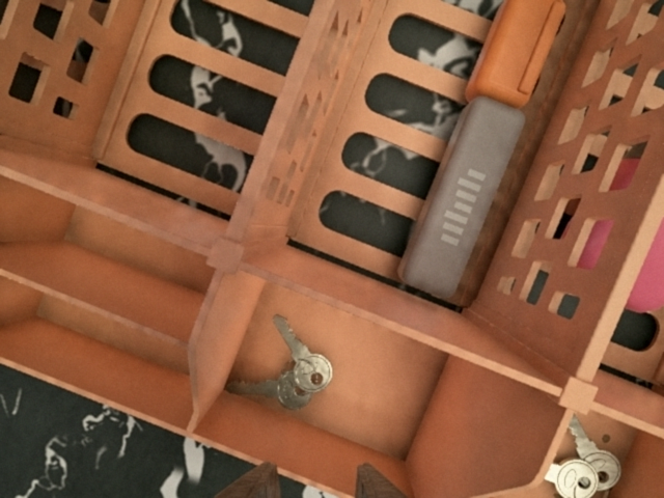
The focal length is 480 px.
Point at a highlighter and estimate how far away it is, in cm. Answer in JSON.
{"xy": [429, 255], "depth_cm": 16.6}
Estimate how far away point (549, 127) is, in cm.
18.0
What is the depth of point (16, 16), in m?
0.126
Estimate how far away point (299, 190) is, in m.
0.179
